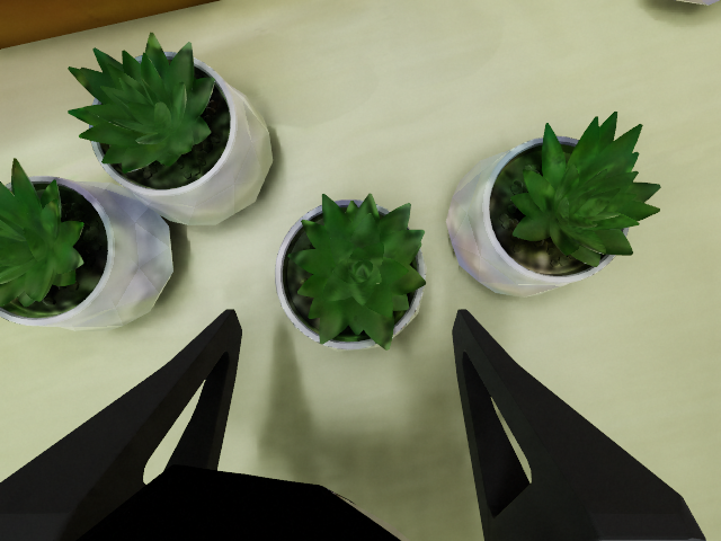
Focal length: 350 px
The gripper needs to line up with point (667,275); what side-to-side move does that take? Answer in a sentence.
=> The lateral move that lines the hand up with point (667,275) is 156 millimetres to the right.
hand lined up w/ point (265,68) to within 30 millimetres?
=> nope
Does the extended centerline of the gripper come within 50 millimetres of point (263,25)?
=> nope
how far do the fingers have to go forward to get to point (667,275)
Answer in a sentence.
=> For the fingertips to be even with point (667,275), the arm must advance 40 millimetres.
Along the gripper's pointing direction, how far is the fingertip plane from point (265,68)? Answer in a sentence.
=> Measured along the approach axis, the fingertips are short of point (265,68) by 114 millimetres.
